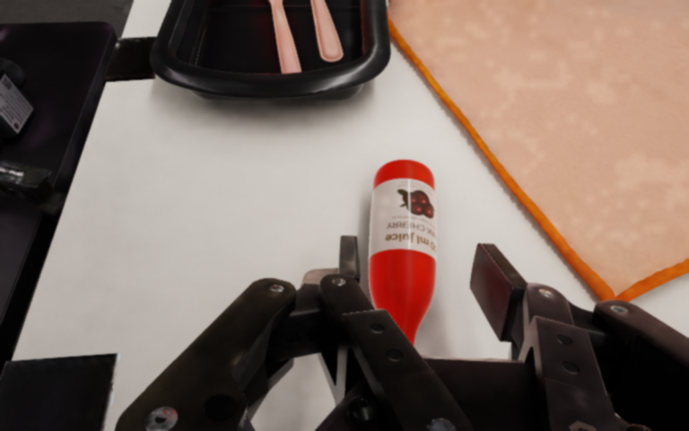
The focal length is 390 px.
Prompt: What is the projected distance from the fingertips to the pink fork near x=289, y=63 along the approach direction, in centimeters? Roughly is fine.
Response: approx. 14 cm

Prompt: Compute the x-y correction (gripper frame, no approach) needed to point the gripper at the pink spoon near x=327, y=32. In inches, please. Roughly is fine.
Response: left 2 in, then up 4 in

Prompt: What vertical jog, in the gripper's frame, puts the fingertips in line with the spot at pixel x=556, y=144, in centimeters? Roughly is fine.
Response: up 3 cm

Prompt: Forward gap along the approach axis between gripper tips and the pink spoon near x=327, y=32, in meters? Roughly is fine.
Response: approx. 0.17 m

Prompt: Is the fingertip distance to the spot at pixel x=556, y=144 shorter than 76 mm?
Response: no

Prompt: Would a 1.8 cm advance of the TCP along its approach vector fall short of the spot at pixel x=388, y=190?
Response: yes

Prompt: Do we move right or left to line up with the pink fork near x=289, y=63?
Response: left

